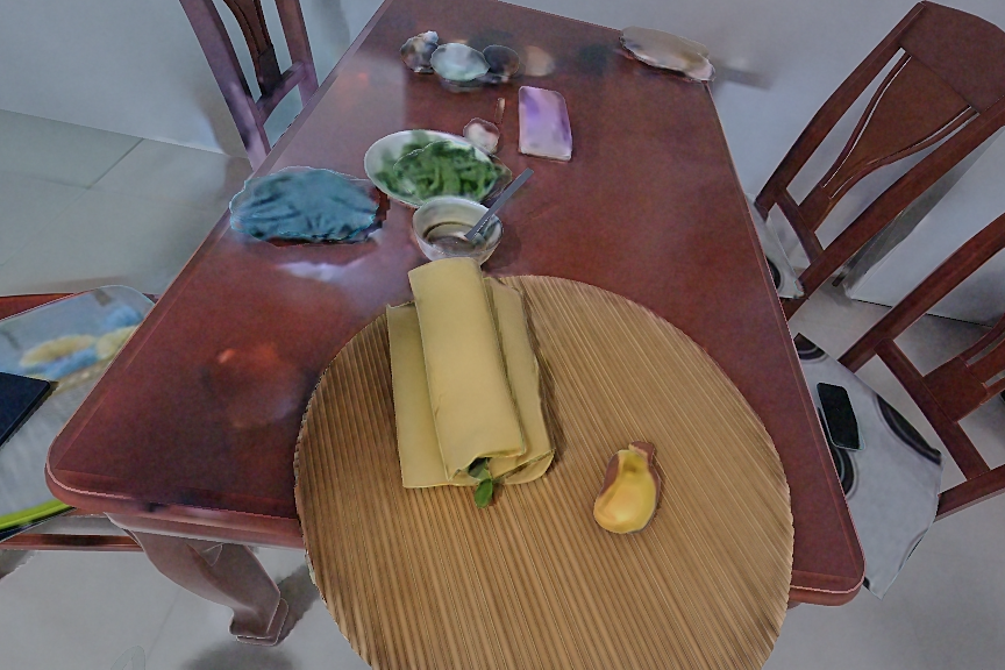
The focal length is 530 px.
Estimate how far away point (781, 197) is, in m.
1.386
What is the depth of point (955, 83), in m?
1.017
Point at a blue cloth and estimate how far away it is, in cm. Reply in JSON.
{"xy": [270, 202], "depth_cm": 65.2}
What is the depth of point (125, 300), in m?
0.880
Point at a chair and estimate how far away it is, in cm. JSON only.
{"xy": [968, 57], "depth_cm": 100.7}
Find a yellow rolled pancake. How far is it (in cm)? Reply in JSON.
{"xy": [465, 425], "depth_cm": 46.5}
